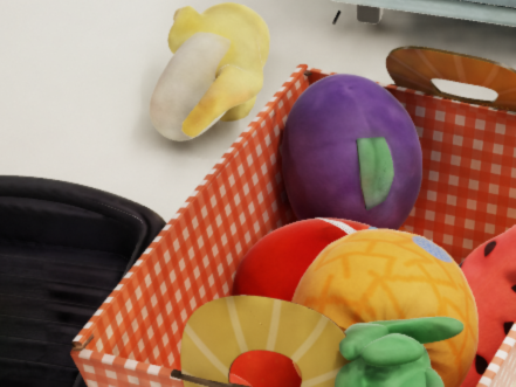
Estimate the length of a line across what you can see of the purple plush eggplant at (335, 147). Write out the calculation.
Actual size ≈ 7.0 cm
Edge pixels: (282, 142), (422, 157)
Apparent size = √((422 − 282)² + (157 − 142)²) = 141 px
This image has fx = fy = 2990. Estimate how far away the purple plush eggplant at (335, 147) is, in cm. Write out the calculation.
Distance from the camera = focal length × actual size ÷ apparent size = 2990 × 7.0 ÷ 141 = 148.4 cm
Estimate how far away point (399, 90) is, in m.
1.51
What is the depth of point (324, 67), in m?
1.72
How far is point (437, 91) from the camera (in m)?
1.50
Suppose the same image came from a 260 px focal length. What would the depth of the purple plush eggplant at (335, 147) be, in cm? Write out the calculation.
Distance from the camera = focal length × actual size ÷ apparent size = 260 × 7.0 ÷ 141 = 12.9 cm
